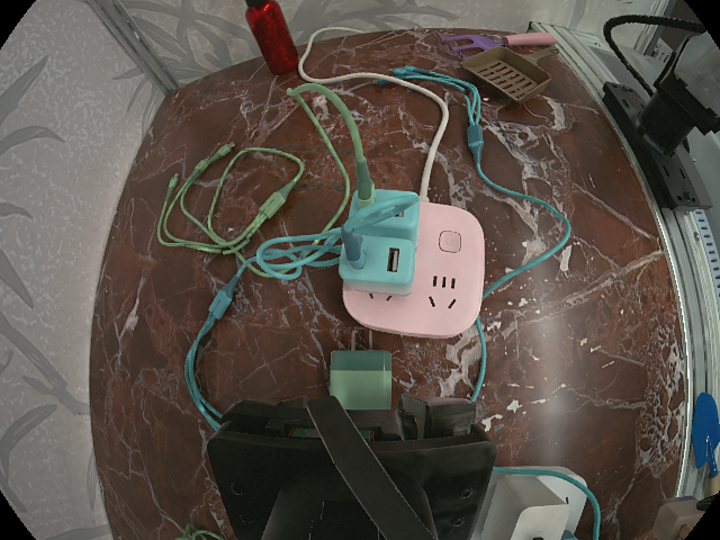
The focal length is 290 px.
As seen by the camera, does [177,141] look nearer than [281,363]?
No

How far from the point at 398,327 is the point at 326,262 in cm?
6.4

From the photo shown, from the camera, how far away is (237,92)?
0.35 meters

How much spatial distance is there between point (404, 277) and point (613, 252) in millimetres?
225

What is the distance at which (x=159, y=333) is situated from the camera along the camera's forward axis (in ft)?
0.82

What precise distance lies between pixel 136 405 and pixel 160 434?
4.7 centimetres

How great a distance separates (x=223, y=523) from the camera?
180 mm

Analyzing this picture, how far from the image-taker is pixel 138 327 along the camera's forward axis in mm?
255

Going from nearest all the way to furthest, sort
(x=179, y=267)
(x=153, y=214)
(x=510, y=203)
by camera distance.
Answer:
(x=510, y=203)
(x=179, y=267)
(x=153, y=214)

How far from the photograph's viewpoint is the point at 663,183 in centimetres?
18.6

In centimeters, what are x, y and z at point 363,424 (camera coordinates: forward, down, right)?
(9.6, 5.7, 0.1)

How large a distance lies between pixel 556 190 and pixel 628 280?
0.374 feet

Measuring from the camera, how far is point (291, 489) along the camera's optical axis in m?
0.07

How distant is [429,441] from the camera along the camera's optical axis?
0.09 m

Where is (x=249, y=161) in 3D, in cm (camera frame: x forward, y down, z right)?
(29.6, -12.2, -12.5)

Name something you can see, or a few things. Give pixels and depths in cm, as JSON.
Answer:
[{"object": "teal charging cable", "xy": [378, 206], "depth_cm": 10.7}, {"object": "teal plug", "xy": [366, 260], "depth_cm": 15.4}, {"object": "green charging cable", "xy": [264, 210], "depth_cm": 25.3}, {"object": "brown litter scoop", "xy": [494, 56], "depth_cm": 28.8}]

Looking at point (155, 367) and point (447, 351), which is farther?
point (155, 367)

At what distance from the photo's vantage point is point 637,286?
0.19m
